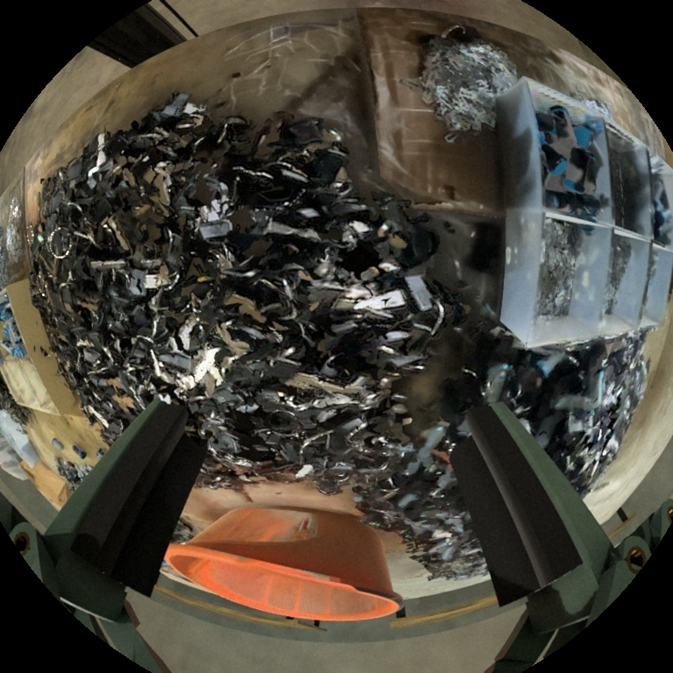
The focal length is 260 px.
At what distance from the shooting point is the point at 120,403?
0.559 feet

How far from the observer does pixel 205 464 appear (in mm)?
186

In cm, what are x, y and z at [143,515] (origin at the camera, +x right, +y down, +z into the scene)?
(-4.6, 4.2, 4.0)

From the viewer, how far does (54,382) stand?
20.1cm

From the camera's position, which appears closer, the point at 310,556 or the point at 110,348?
the point at 110,348

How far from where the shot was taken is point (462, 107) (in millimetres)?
112

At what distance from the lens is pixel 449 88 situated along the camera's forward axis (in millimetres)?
105

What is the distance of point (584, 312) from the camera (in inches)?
5.82

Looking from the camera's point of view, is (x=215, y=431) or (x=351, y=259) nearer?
(x=351, y=259)

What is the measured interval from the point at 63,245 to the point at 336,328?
0.719ft

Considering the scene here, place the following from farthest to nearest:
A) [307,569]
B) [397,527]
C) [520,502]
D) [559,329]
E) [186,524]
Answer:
1. [186,524]
2. [397,527]
3. [307,569]
4. [559,329]
5. [520,502]

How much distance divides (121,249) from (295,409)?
18.0 cm

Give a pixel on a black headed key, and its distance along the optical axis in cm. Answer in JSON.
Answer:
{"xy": [57, 237], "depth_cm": 11.3}

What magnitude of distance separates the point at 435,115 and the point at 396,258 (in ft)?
0.347

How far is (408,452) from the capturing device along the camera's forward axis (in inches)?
8.90

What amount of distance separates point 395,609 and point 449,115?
1.657 feet

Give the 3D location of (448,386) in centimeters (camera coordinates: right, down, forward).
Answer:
(9.2, 4.1, 20.2)

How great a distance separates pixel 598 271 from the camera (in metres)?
0.126

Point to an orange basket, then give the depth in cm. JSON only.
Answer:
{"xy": [350, 560], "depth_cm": 20.7}
